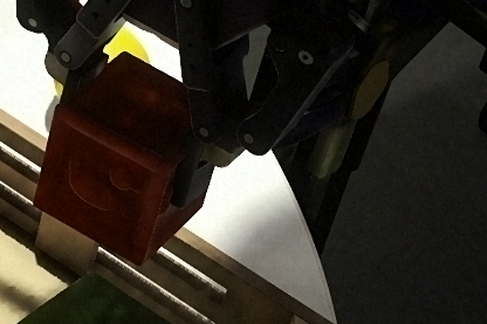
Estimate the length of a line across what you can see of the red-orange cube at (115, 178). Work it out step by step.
True span ~ 7.4 cm
Opposite edges: (83, 235), (174, 77)
Apparent span = sqrt((174 - 83)**2 + (235 - 77)**2) = 182 px
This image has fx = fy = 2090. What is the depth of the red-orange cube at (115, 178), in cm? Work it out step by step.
Distance from the camera = focal length * true span / apparent span = 2090 * 7.4 / 182 = 85.0 cm
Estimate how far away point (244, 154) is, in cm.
106.6
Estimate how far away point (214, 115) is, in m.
0.795
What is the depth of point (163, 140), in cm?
81.8
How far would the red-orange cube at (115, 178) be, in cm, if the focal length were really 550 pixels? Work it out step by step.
Distance from the camera = focal length * true span / apparent span = 550 * 7.4 / 182 = 22.4 cm
